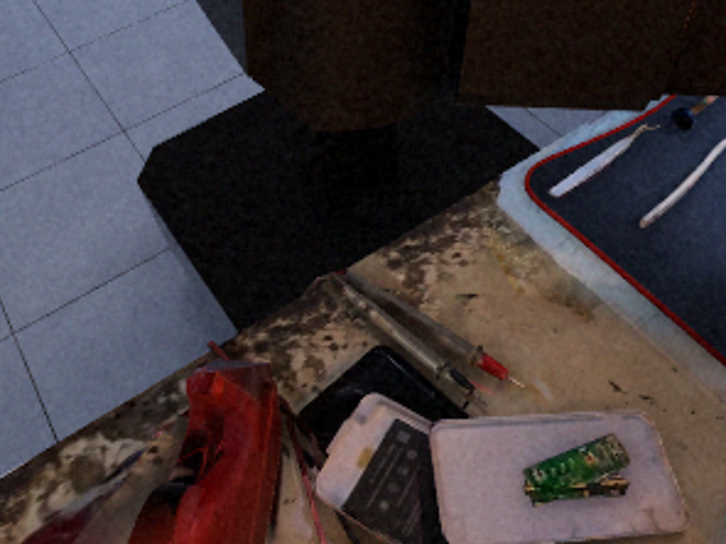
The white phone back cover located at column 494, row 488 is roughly 69 millimeters across.
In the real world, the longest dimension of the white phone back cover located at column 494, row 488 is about 137 millimeters.
